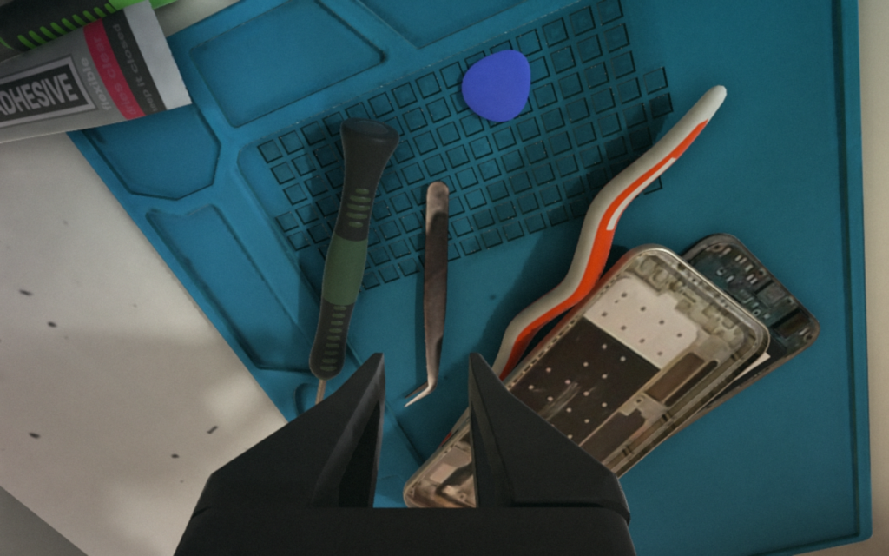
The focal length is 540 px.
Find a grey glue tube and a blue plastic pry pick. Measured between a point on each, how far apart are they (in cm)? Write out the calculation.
Grey glue tube: at (38, 89), depth ≈ 15.3 cm
Blue plastic pry pick: at (508, 82), depth ≈ 16.2 cm
Difference across the image ≈ 13.3 cm
Depth difference = 16.2 − 15.3 = 0.9 cm
Total distance = √(difference across the image² + depth difference²) = √(13.3² + 0.9²) = 13.3 cm
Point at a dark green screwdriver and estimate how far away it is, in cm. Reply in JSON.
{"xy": [360, 137], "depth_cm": 15.6}
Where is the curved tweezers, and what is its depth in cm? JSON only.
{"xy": [432, 250], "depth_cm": 19.1}
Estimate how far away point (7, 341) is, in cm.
22.1
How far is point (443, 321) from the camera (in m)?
0.205
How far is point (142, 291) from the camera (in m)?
0.208
